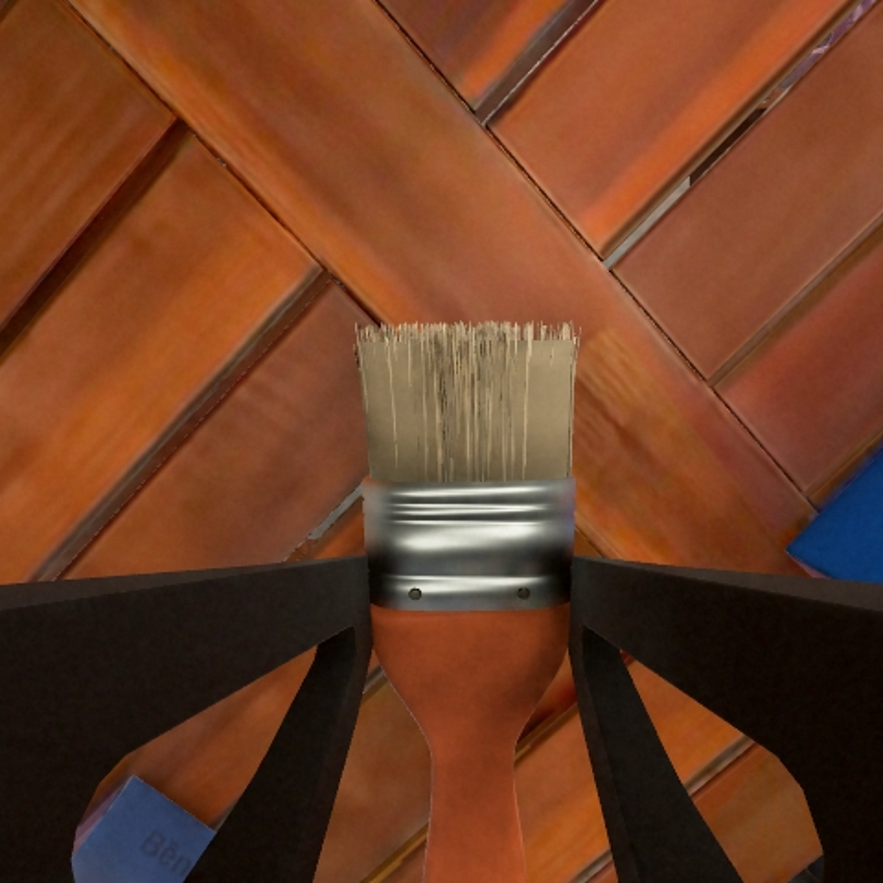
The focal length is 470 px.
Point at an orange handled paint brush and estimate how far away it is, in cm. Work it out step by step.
Location: (435, 492)
Edges: (369, 601), (570, 601)
Size in pixels = 570 - 369 = 201 px
Physical size ≈ 3.4 cm
Distance from the camera = focal length * physical size / size in pixels = 470 * 3.4 / 201 = 8.0 cm
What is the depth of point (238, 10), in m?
0.103
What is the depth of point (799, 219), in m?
0.114
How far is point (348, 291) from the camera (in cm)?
11.4
